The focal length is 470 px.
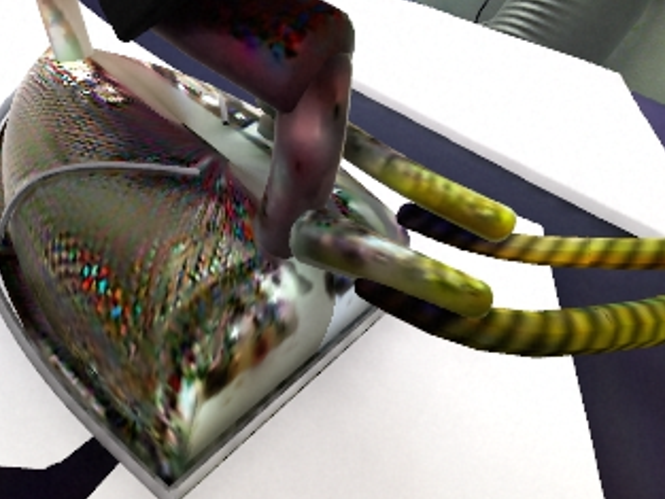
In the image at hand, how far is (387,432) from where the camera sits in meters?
0.166

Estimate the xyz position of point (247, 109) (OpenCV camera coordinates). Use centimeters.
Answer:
(-3.8, -5.7, 18.2)

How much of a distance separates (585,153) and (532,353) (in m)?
0.303

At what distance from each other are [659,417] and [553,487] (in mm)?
74

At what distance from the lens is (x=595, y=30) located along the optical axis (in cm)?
62.9

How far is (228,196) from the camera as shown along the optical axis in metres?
0.138

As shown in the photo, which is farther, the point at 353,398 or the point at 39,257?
the point at 353,398

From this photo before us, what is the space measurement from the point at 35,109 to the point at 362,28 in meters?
0.345

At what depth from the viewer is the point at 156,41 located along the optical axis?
1.021 ft

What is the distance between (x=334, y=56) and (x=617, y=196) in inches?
11.34

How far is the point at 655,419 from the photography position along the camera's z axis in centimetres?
22.1

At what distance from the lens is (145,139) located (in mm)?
143

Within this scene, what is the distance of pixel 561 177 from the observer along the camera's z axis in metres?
0.333

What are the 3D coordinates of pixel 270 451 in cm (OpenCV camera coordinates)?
(-2.2, 6.2, 14.6)

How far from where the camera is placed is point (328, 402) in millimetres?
165
